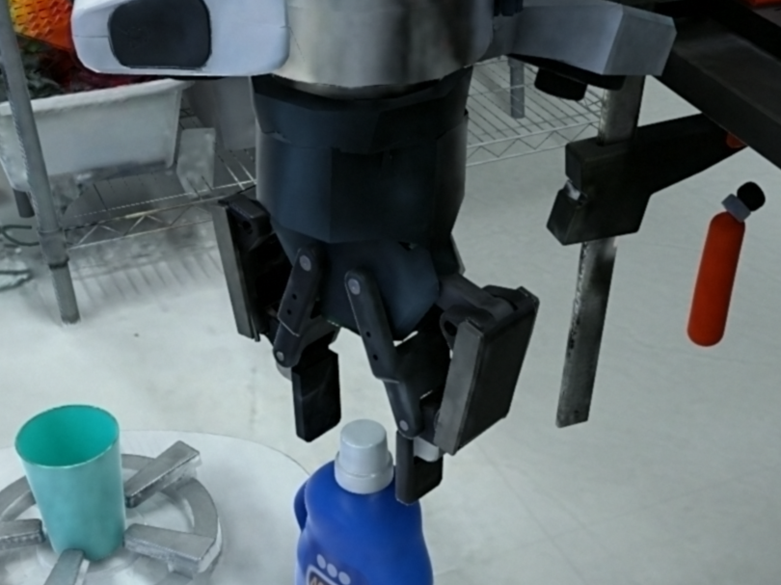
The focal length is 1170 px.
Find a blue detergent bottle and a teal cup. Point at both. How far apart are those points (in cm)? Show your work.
Blue detergent bottle: at (376, 577), depth ≈ 50.2 cm
Teal cup: at (61, 458), depth ≈ 59.0 cm
Offset in the image plane ≈ 16.8 cm
Depth offset = 59.0 − 50.2 = 8.8 cm
Total distance = √(offset in the image plane² + depth offset²) = √(16.8² + 8.8²) = 19.0 cm
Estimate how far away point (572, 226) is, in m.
0.534
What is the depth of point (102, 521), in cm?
57.3
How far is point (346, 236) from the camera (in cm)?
38.6
